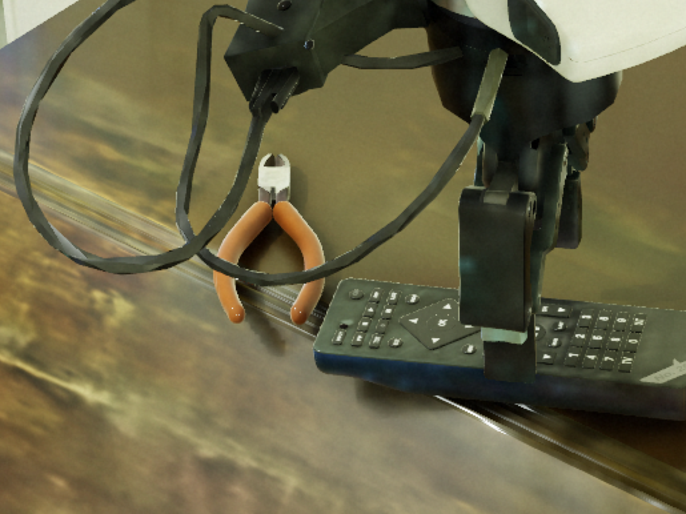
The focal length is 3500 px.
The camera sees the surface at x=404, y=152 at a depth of 162 centimetres.
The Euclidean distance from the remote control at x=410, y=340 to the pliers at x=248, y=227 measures 12 centimetres.
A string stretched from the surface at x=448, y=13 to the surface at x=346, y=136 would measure 29 centimetres.
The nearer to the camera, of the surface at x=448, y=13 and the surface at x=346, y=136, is the surface at x=448, y=13.
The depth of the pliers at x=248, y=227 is 155 centimetres.
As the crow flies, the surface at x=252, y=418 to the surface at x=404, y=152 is 17 centimetres.
